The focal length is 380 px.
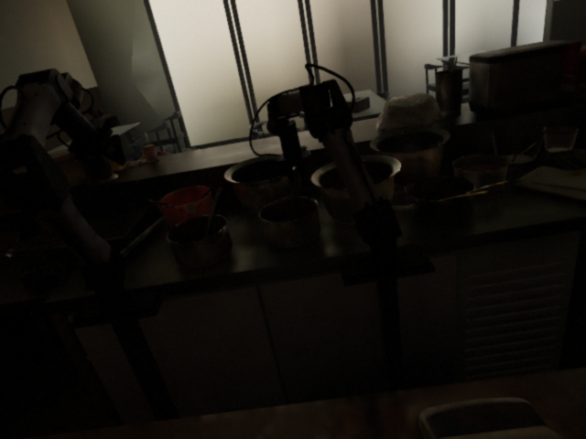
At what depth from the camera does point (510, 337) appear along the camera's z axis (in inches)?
46.94

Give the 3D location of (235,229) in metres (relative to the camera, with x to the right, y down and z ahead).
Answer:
(-0.189, 0.032, 1.267)

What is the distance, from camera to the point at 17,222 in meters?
1.469

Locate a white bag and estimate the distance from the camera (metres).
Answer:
(391, 117), 1.454 metres

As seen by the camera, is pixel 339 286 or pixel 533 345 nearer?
pixel 339 286

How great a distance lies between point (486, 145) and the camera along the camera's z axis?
4.909ft

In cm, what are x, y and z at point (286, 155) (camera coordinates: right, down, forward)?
(-2.1, -19.7, 116.8)

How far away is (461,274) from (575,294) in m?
0.438

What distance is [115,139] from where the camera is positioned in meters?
0.957

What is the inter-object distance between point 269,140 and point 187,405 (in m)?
1.115

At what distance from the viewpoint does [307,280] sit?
1.062 metres

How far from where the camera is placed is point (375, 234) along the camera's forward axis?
863mm

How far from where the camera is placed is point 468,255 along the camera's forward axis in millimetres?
1071

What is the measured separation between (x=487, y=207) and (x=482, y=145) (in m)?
0.495

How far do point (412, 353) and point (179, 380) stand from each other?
0.732m

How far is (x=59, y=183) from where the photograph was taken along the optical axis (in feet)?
2.346

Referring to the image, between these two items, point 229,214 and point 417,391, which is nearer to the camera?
point 417,391

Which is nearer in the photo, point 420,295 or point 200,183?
point 420,295
